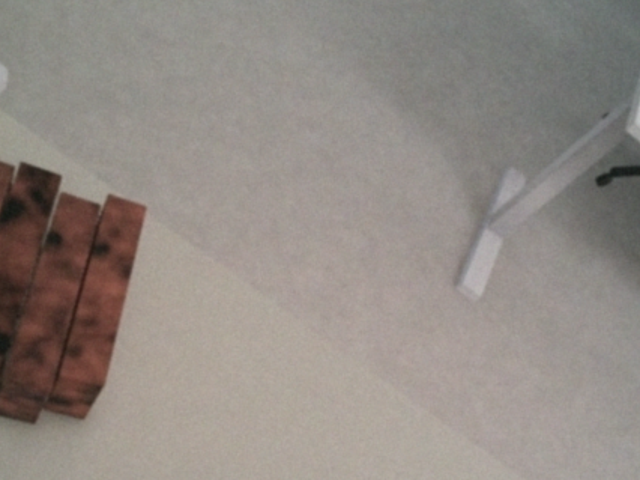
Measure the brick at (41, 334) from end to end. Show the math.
Physical span ≈ 24.9 cm
Opposite edges: (15, 419), (84, 198)
Span in the image = sqrt((84 - 15)^2 + (419 - 198)^2) = 232 px
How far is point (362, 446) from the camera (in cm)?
96.7
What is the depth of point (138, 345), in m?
0.90
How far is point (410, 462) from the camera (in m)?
0.99
